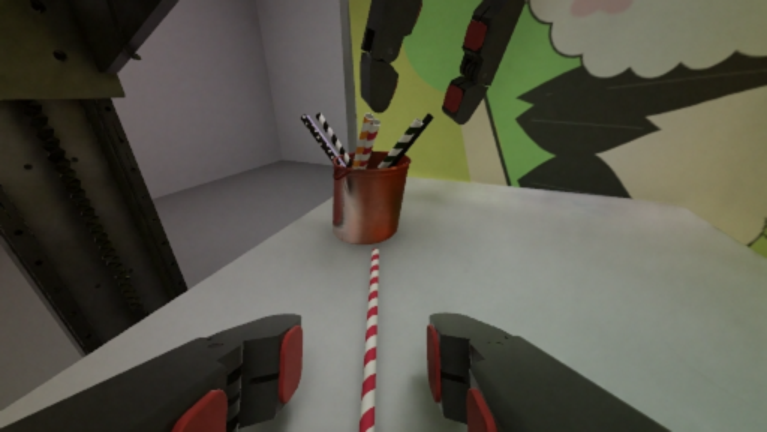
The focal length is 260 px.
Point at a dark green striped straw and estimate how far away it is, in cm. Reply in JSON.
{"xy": [414, 126], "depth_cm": 27.1}
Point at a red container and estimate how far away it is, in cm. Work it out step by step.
Location: (357, 209)
Opposite edges: (332, 197), (402, 197)
Apparent size = 402 - 332 = 70 px
Actual size: about 9.1 cm
Depth = focal length * actual size / apparent size = 260 * 9.1 / 70 = 33.8 cm
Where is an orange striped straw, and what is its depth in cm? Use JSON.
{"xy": [366, 126], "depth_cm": 25.1}
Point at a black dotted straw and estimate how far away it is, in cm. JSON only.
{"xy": [322, 144], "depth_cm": 35.1}
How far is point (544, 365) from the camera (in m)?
0.091
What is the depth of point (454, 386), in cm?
12.5
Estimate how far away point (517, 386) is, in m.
0.077
